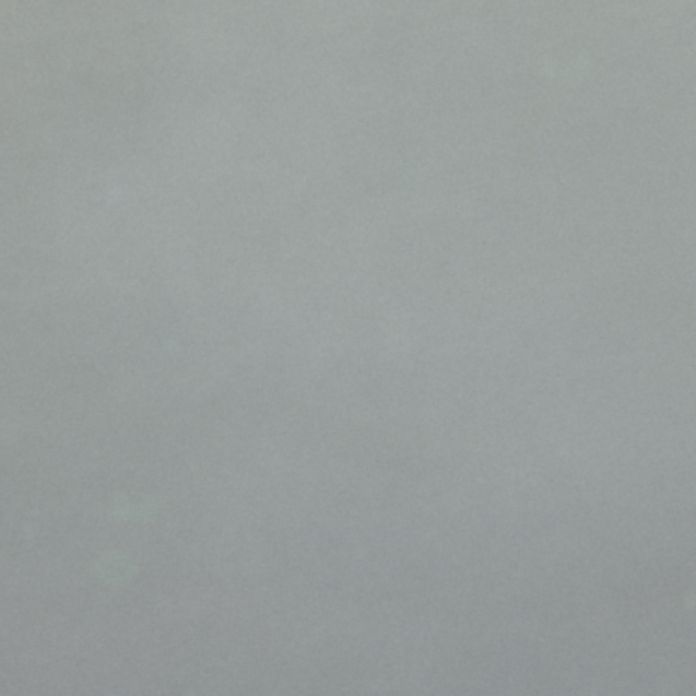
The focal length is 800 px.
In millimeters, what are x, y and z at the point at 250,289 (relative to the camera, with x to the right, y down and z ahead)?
(-45, -28, 363)

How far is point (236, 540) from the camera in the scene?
0.365m

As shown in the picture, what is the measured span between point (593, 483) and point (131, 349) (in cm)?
22.1

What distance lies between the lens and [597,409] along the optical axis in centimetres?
37.7

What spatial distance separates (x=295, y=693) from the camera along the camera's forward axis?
368 mm

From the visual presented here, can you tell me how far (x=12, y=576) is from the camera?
0.358m

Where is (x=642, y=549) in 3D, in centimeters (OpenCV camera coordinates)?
(13.6, 9.2, 38.0)

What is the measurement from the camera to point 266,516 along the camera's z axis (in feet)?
1.200

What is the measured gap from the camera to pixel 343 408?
36.7cm

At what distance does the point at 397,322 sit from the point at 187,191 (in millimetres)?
114

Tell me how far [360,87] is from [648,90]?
0.138 meters

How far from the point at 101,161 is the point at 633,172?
0.248 metres

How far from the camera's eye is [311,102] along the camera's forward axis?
1.192 feet

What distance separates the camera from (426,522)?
371 mm

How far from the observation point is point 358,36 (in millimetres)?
364

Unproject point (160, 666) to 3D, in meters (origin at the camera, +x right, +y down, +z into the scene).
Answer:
(-0.084, 0.141, 0.364)

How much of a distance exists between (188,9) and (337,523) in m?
0.246
